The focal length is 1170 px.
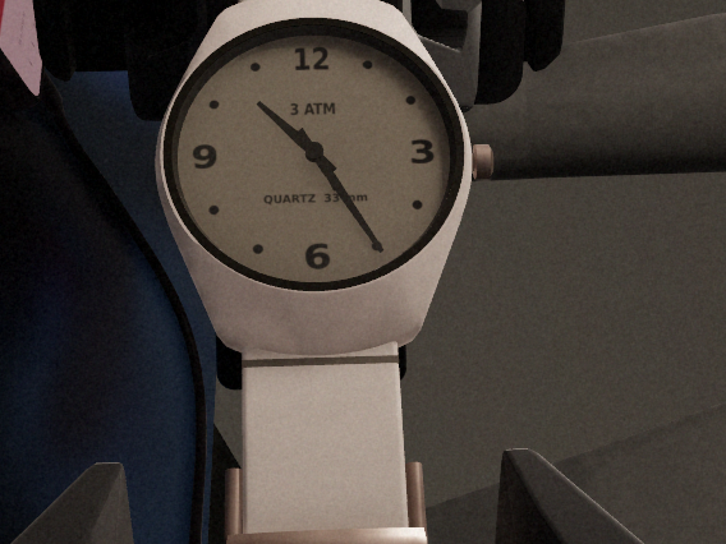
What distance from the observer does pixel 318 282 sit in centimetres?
11.8

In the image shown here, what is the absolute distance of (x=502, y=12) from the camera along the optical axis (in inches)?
8.33

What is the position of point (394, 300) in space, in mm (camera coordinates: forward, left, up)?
(119, -3, -3)

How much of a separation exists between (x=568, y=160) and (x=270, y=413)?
49.7cm

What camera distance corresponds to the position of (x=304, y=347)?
11.9cm

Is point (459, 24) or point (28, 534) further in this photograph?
point (459, 24)

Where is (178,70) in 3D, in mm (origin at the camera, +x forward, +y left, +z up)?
(175, 28, 30)

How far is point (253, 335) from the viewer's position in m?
0.119

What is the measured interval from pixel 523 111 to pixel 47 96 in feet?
0.791

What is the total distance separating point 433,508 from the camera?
53.0 centimetres

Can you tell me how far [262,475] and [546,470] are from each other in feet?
0.091

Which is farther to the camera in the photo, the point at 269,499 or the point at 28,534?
the point at 269,499

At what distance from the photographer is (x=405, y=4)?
0.141m

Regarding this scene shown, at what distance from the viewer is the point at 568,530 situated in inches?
3.63

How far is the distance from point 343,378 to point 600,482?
405 millimetres

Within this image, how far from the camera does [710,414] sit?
511mm

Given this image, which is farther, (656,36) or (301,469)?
(656,36)
